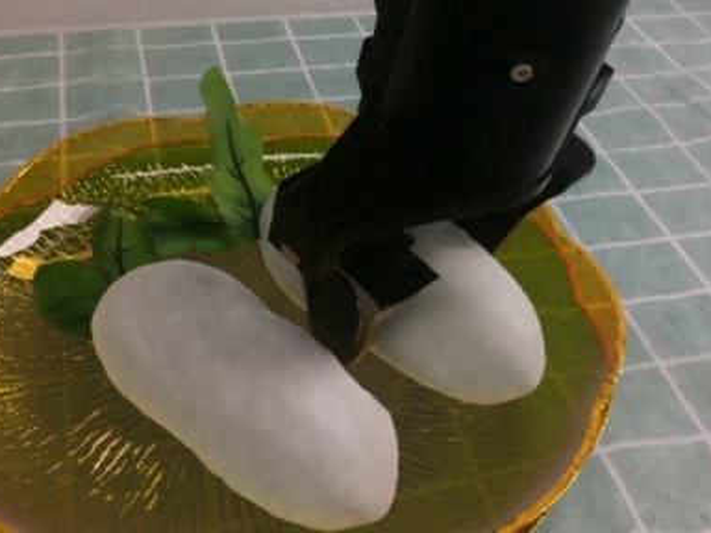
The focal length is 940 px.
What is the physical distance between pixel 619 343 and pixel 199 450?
145 millimetres

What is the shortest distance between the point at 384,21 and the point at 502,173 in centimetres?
5.5

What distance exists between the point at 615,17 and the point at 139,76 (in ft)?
1.212

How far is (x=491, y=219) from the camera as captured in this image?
34.9 centimetres

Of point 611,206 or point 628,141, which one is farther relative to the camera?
point 628,141

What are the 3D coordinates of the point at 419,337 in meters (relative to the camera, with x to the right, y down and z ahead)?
(0.022, 0.024, 0.321)

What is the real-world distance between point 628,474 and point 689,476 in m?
0.025

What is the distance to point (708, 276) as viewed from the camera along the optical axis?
43.4 cm

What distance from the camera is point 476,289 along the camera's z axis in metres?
0.318

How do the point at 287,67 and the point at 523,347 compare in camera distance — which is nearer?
the point at 523,347

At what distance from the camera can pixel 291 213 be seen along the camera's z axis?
0.255m

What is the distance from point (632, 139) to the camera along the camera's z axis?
1.714 feet

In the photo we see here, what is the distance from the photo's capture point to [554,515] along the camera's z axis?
321 millimetres

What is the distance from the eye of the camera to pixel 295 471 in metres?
0.273

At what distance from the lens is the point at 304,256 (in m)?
0.260

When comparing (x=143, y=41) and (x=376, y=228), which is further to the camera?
(x=143, y=41)

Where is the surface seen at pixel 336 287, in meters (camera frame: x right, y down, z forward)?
(-0.007, 0.007, 0.315)
